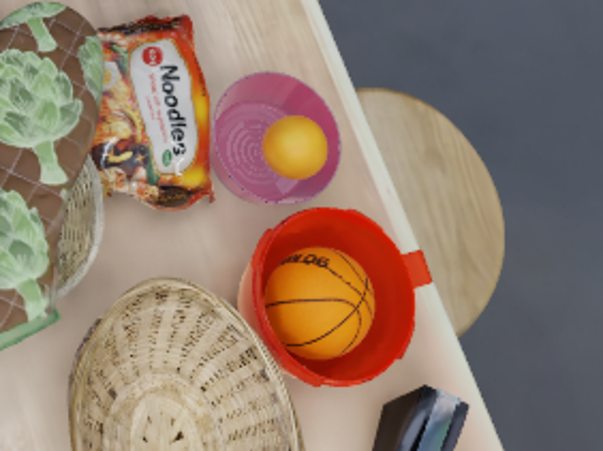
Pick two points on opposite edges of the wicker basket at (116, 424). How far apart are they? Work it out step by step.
Physical size ≈ 15.8 cm
Opposite edges: (74, 374), (282, 374)
Apparent size = 282 − 74 = 208 px
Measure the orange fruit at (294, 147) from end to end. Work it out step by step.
Physical size ≈ 5.5 cm
Opposite edges: (261, 147), (326, 147)
Apparent size = 326 − 261 = 65 px
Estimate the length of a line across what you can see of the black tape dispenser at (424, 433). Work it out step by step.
Physical size ≈ 6.6 cm
Opposite edges: (378, 422), (457, 442)
Apparent size = √((457 − 378)² + (442 − 422)²) = 81 px
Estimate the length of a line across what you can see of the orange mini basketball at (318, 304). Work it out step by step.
Physical size ≈ 8.6 cm
Opposite edges: (318, 247), (318, 358)
Apparent size = 358 − 247 = 111 px
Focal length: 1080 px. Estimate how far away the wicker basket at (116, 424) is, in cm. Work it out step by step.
Distance from the camera = focal length × physical size / apparent size = 1080 × 15.8 / 208 = 82.0 cm
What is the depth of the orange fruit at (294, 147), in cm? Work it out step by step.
Distance from the camera = focal length × physical size / apparent size = 1080 × 5.5 / 65 = 91.4 cm
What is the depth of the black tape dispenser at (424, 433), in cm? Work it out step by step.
Distance from the camera = focal length × physical size / apparent size = 1080 × 6.6 / 81 = 88.0 cm
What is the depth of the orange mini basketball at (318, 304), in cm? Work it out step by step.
Distance from the camera = focal length × physical size / apparent size = 1080 × 8.6 / 111 = 83.7 cm
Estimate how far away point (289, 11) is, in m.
1.024
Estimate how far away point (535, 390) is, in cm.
215.1
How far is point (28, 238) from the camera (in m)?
0.768
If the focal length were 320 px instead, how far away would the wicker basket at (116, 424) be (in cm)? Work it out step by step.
Distance from the camera = focal length × physical size / apparent size = 320 × 15.8 / 208 = 24.3 cm
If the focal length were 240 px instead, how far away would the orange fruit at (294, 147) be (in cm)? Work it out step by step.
Distance from the camera = focal length × physical size / apparent size = 240 × 5.5 / 65 = 20.3 cm
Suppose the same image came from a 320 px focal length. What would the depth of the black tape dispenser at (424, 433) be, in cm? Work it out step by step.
Distance from the camera = focal length × physical size / apparent size = 320 × 6.6 / 81 = 26.1 cm
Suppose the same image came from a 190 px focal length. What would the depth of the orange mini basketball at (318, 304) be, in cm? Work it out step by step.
Distance from the camera = focal length × physical size / apparent size = 190 × 8.6 / 111 = 14.7 cm
